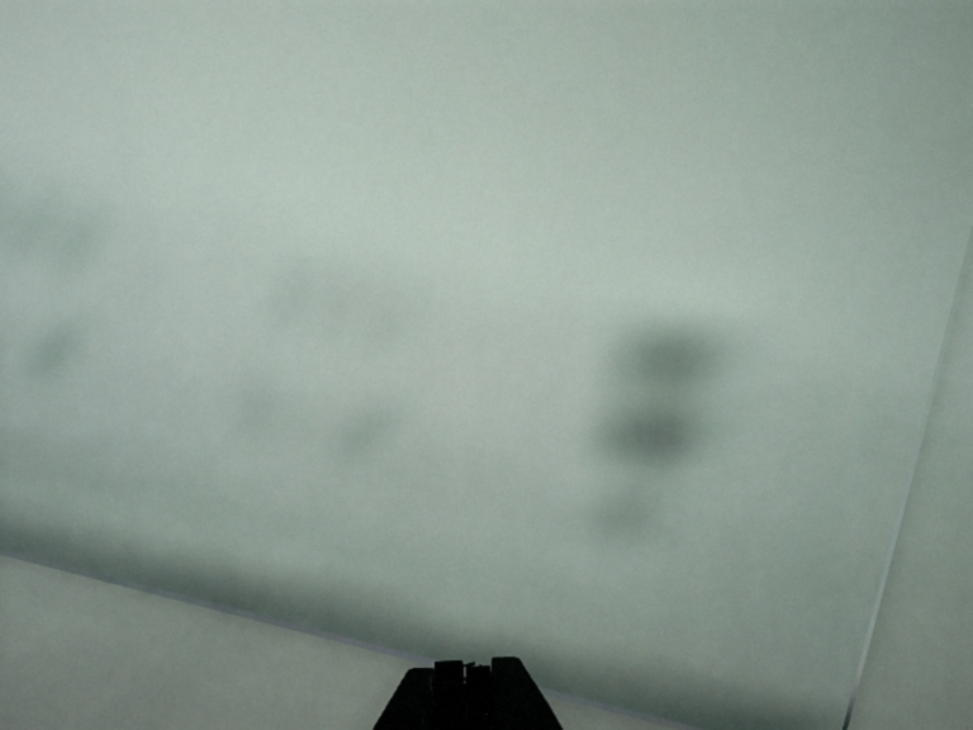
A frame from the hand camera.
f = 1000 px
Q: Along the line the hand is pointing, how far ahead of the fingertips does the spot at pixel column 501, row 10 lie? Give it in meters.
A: 0.068
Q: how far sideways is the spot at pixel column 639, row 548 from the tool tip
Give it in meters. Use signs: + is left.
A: -0.023
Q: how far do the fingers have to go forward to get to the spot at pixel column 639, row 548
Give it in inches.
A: 1.5
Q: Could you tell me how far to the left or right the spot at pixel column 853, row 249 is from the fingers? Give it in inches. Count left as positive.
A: -2.0
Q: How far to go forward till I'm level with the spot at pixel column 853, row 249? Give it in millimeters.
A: 54
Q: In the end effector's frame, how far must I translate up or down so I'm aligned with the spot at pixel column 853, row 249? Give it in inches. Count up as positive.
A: 1.1
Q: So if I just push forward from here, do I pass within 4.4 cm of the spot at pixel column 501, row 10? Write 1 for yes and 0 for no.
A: 0
